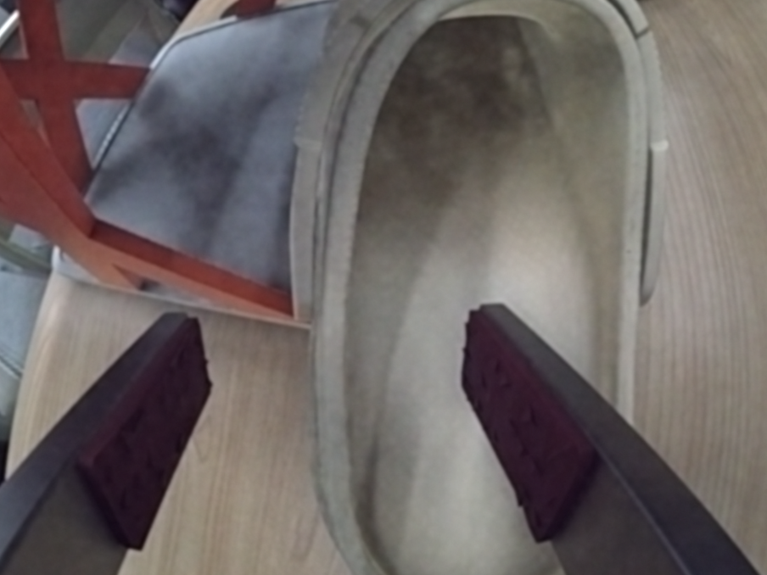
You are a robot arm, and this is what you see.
(1) What horizontal-and-vertical displacement aligns the gripper with the point at (428, 234)? In centimetres, please. Leave out the unit. Positive means right and up.
Solution: (3.0, 1.1)
(2) Say how far the tool tip is from the point at (754, 379). In centimetres, please. Leave out the unit.
Solution: 17.3
(3) To reach the point at (523, 153), how far do I go left or right, up or down, forward or back? In centimetres, please. Leave out the unit. Count right and up and forward as positive.
Solution: (6.7, 3.9, 6.8)
(4) Along the approach vector, what's the offset from the TCP to the point at (428, 234)? In centimetres, please. Leave out the unit.
Solution: 5.6
